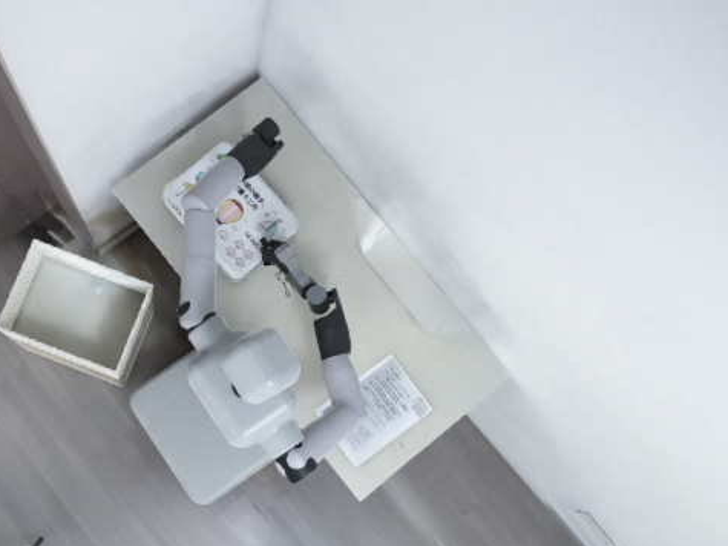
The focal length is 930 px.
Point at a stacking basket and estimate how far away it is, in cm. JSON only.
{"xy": [42, 310], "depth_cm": 307.4}
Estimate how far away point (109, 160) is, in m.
2.73
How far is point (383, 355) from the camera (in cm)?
282.0
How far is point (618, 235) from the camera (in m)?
1.78
